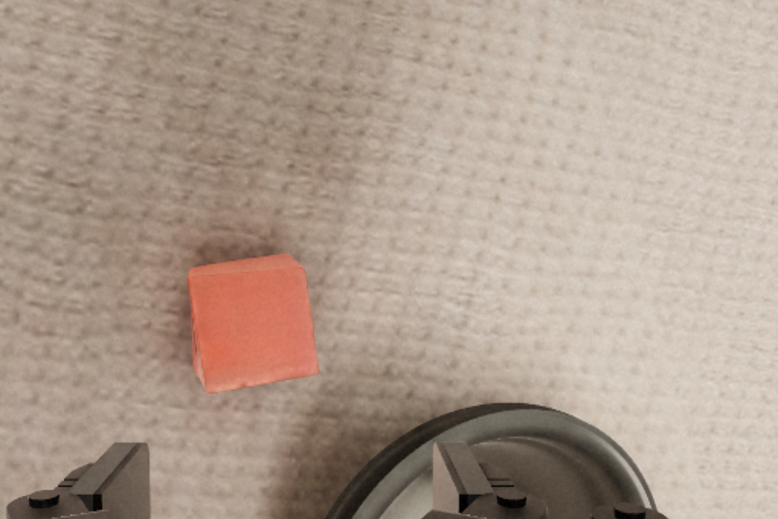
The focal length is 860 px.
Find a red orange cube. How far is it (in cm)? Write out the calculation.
Location: (264, 328)
Edge pixels: (192, 331), (311, 314)
Size in pixels = √((311 - 192)² + (331 - 314)²) = 120 px
Physical size ≈ 3.7 cm
Depth = focal length · physical size / size in pixels = 860 · 3.7 / 120 = 26.5 cm
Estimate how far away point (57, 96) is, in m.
0.274
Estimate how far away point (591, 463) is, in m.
0.287
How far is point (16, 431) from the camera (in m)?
0.280
